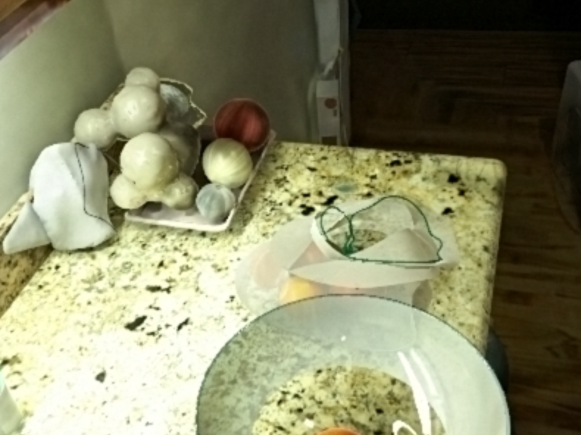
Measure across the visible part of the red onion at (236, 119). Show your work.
Actual size ≈ 9.3 cm
Opposite edges: (217, 111), (268, 133)
Size in pixels = √((268 - 217)² + (133 - 111)²) = 56 px
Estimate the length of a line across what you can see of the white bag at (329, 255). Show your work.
Actual size ≈ 28.0 cm
Opposite edges: (242, 259), (458, 251)
Size in pixels = √((458 - 242)² + (259 - 251)²) = 216 px
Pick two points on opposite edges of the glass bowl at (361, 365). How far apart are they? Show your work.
Actual size ≈ 29.6 cm
Opposite edges: (194, 426), (510, 426)
Size in pixels = 510 - 194 = 316 px
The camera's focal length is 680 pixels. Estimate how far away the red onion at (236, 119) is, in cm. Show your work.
Depth = focal length · actual size / size in pixels = 680 · 9.3 / 56 = 112.9 cm
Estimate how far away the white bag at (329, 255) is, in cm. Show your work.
Depth = focal length · actual size / size in pixels = 680 · 28.0 / 216 = 88.1 cm
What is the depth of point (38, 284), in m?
1.01
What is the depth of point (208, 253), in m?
1.00
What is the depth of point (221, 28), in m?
1.62
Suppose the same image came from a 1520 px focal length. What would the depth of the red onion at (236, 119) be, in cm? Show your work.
Depth = focal length · actual size / size in pixels = 1520 · 9.3 / 56 = 252.4 cm
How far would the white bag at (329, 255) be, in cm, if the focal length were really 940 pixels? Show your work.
Depth = focal length · actual size / size in pixels = 940 · 28.0 / 216 = 121.9 cm
